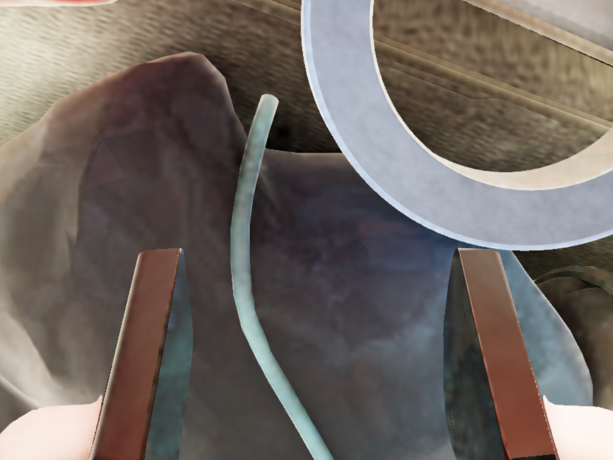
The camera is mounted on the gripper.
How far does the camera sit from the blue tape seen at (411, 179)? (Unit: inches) 7.6 inches
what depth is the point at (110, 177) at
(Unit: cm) 22.8 centimetres
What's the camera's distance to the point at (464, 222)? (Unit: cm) 19.7 centimetres
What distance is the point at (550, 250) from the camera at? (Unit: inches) 13.7 inches
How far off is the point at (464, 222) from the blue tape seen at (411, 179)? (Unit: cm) 1.6 centimetres
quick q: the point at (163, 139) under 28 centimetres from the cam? Yep
